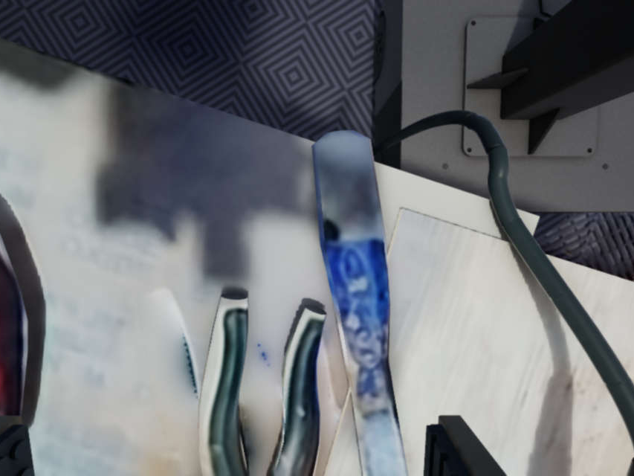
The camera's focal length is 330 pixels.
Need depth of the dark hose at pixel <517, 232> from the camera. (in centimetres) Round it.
18 cm.
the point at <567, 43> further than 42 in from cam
No.
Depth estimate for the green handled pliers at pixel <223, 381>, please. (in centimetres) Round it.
18 cm.
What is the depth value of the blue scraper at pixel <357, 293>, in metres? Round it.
0.18 m.
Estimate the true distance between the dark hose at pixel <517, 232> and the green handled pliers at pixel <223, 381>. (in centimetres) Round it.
18 cm.
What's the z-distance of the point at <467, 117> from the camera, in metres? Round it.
0.23 m.
